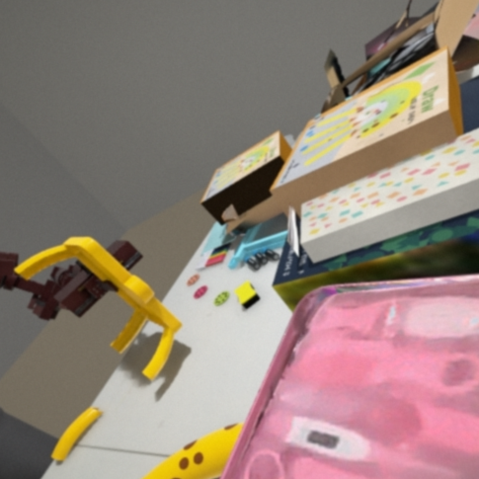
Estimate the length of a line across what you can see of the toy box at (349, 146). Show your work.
True size ~ 24.3 cm
Edges: (269, 191), (459, 87)
Size in pixels = sqrt((459 - 269)**2 + (191 - 87)**2) = 217 px
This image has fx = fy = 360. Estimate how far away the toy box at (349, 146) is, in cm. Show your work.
Depth = focal length * true size / size in pixels = 360 * 24.3 / 217 = 40.3 cm
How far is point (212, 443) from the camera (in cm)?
35.6
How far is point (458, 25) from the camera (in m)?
0.478
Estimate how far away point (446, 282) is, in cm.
23.5
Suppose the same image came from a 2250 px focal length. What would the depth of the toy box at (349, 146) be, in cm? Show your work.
Depth = focal length * true size / size in pixels = 2250 * 24.3 / 217 = 252.0 cm
